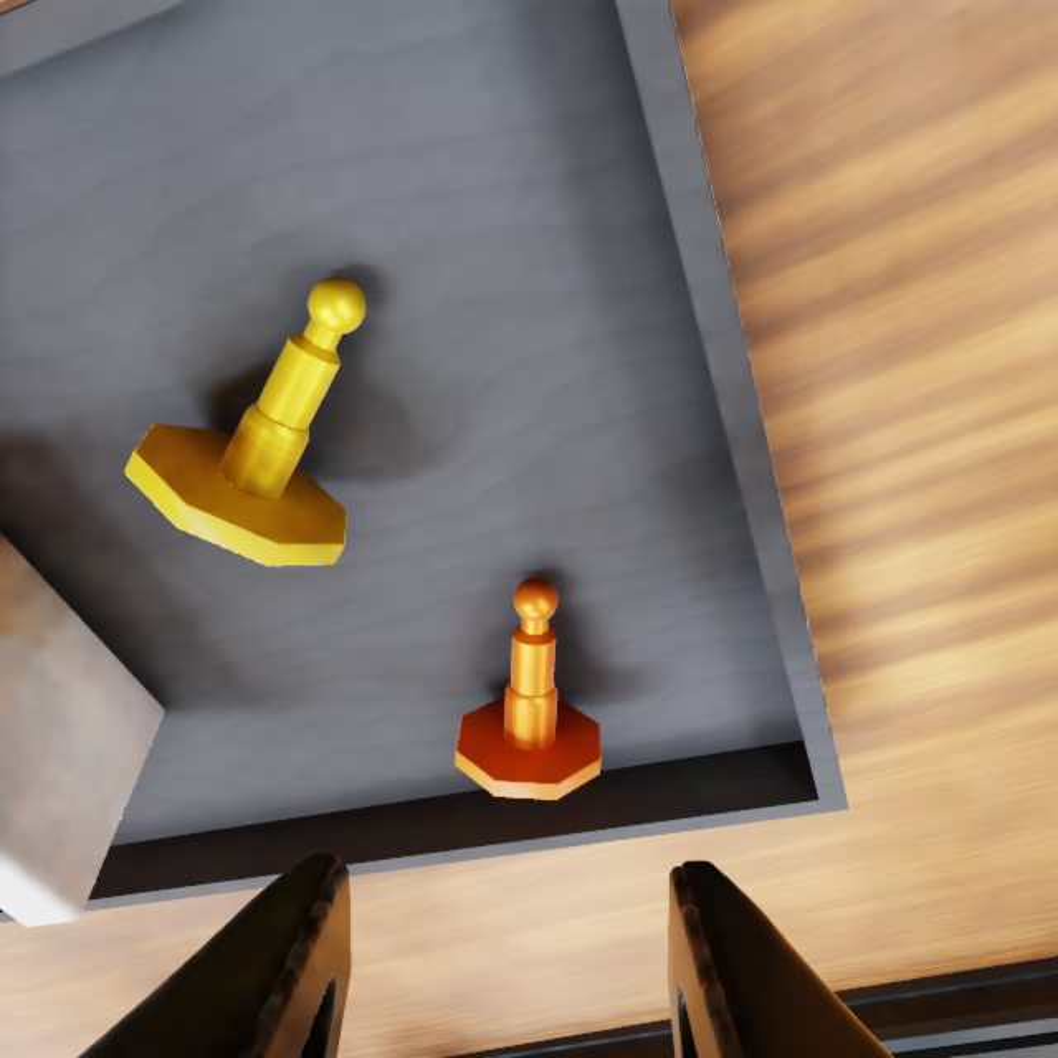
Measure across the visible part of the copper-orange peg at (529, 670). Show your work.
True span ≈ 3.0 cm
Opposite edges: (529, 578), (529, 798)
Span in pixels = 798 − 578 = 220 px
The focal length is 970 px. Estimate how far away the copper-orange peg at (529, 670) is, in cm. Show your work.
Depth = focal length × true span / span in pixels = 970 × 3.0 / 220 = 13.2 cm
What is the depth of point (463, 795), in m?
0.167
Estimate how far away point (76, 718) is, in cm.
13.6
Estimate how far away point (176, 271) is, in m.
0.104
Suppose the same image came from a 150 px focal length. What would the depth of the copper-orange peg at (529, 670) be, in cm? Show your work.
Depth = focal length × true span / span in pixels = 150 × 3.0 / 220 = 2.0 cm
